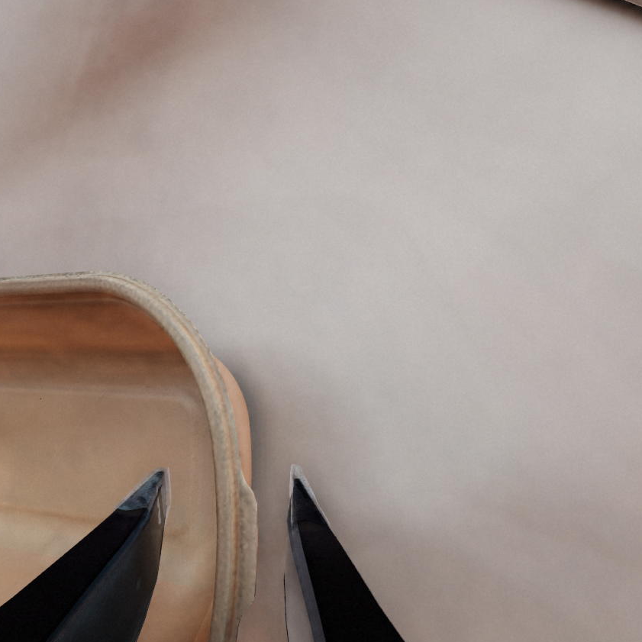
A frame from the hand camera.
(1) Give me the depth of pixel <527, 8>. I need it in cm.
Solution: 11.8 centimetres
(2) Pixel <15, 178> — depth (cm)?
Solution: 16.1 centimetres
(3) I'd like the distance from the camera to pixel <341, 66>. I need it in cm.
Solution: 13.0 centimetres
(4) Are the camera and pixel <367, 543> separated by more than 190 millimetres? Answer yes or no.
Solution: no
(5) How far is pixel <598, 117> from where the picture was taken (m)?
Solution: 0.111 metres
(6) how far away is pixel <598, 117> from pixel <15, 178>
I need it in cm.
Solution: 21.7 centimetres
